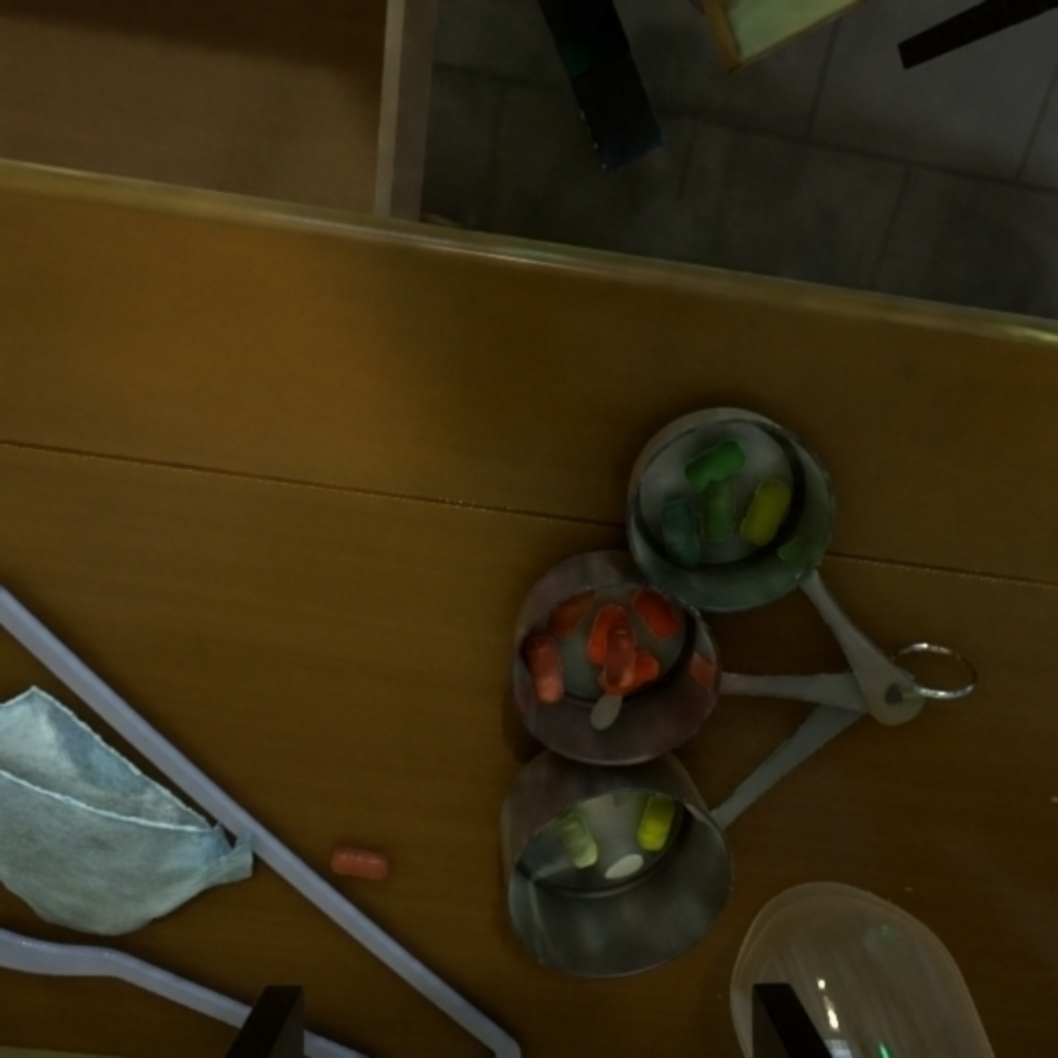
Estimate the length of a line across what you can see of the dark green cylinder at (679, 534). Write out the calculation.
Physical size ~ 2.4 cm
Opposite edges: (674, 500), (685, 568)
Size in pixels = sqrt((685 - 674)**2 + (568 - 500)**2) = 69 px
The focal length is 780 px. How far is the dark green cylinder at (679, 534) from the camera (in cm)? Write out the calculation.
Depth = focal length * physical size / size in pixels = 780 * 2.4 / 69 = 27.1 cm
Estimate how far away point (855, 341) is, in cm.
25.2
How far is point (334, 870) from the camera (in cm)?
32.5
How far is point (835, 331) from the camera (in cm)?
25.1
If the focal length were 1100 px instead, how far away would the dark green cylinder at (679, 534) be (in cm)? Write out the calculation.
Depth = focal length * physical size / size in pixels = 1100 * 2.4 / 69 = 38.3 cm
